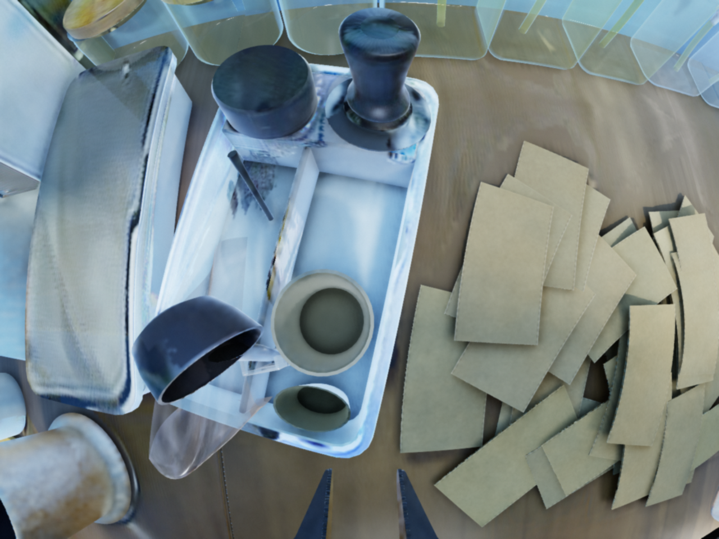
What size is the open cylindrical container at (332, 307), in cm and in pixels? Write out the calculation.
Physical size ≈ 5.5 cm
Edge pixels: (322, 269), (322, 376)
Size in the image = 376 - 269 = 107 px
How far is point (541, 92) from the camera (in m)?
0.28
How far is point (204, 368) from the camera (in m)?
0.14
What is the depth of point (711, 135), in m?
0.28
